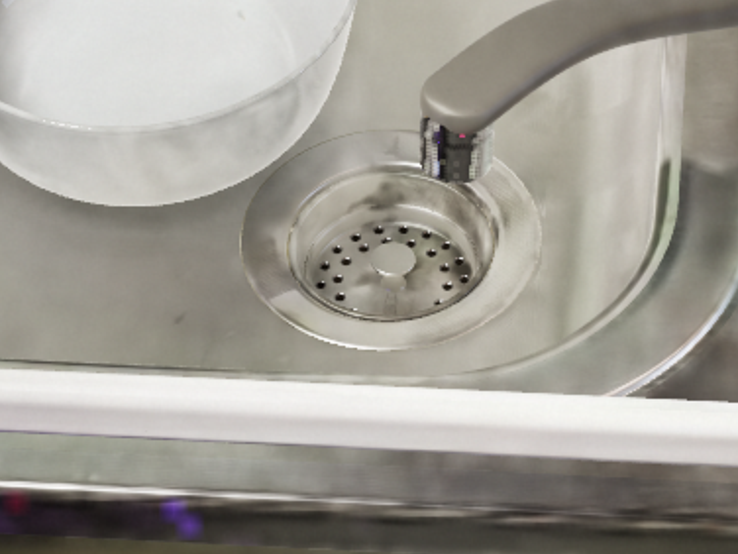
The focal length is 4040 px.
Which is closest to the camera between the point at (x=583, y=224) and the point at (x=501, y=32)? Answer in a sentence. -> Depth-wise, of the point at (x=583, y=224) and the point at (x=501, y=32), the nearer is the point at (x=501, y=32).
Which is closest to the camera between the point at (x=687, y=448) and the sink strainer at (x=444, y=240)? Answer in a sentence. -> Depth-wise, of the point at (x=687, y=448) and the sink strainer at (x=444, y=240), the nearer is the point at (x=687, y=448).
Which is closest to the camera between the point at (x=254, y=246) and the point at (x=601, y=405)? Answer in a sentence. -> Depth-wise, of the point at (x=254, y=246) and the point at (x=601, y=405), the nearer is the point at (x=601, y=405).
